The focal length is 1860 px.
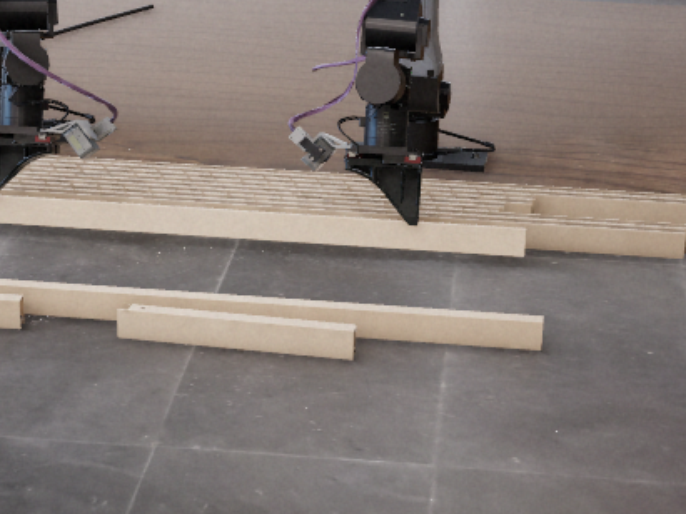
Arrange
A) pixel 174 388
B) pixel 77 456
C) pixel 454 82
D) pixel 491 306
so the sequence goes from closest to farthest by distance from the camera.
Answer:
pixel 77 456 → pixel 174 388 → pixel 491 306 → pixel 454 82

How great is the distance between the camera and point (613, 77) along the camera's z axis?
3243 millimetres

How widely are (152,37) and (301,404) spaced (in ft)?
4.941

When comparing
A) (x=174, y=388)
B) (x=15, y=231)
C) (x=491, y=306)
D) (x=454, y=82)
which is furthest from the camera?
(x=454, y=82)

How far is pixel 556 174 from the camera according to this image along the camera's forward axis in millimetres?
2745

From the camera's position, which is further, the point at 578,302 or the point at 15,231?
the point at 15,231

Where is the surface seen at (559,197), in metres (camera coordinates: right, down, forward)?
(0.304, -0.083, 2.610)

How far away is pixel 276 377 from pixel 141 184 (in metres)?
0.586

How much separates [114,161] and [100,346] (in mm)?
582

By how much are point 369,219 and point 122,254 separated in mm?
330

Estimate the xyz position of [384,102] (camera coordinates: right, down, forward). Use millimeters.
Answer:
(52, -194, 2338)

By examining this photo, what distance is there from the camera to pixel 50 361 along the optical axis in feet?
7.011

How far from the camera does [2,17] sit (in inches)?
96.10

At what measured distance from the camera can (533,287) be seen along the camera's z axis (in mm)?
2387

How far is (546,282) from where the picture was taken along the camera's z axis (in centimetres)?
240.4

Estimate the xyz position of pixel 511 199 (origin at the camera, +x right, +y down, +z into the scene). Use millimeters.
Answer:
(235, -80, 2593)

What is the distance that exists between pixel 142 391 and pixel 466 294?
1.604 ft

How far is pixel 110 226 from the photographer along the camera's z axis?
2.476 metres

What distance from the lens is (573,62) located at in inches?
131.03

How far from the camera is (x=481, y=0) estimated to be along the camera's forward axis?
3.747m

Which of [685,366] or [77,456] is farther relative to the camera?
[685,366]

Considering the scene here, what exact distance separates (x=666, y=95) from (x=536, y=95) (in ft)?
0.731

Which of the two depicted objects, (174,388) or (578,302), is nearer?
(174,388)
